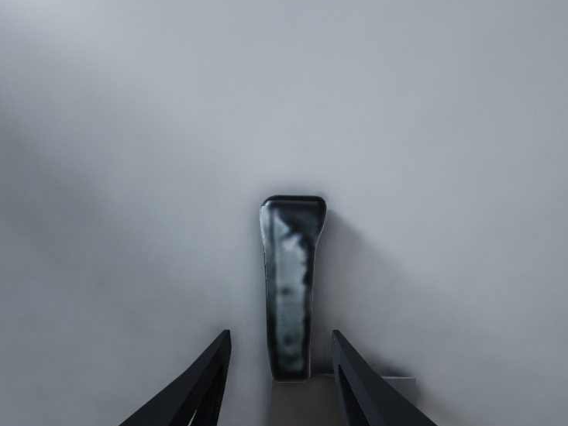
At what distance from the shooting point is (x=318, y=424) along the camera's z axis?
0.403 ft

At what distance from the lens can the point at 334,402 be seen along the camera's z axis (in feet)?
0.396

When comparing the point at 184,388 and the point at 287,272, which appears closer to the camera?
the point at 184,388

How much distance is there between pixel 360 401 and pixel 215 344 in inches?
2.47

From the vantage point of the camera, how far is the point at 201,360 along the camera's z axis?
0.084 m

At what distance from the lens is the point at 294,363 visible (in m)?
0.110

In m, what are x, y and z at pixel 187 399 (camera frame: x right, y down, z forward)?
(-0.030, 0.059, 0.066)

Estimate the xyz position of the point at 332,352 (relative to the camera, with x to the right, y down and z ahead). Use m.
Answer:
(0.026, 0.074, 0.110)

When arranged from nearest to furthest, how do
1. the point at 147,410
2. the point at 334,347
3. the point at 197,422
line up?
the point at 147,410, the point at 197,422, the point at 334,347

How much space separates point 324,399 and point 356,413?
4.2 cm

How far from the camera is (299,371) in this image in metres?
0.111

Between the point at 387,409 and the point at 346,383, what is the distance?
0.130 feet

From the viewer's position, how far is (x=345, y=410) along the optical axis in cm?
8.9

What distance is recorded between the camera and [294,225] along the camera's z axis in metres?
0.099

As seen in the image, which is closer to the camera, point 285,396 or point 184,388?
point 184,388

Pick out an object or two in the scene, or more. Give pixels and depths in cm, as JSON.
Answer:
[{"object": "cleaver", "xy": [304, 214], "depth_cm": 9.8}]

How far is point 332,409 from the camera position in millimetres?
121

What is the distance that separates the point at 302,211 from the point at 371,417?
74 millimetres
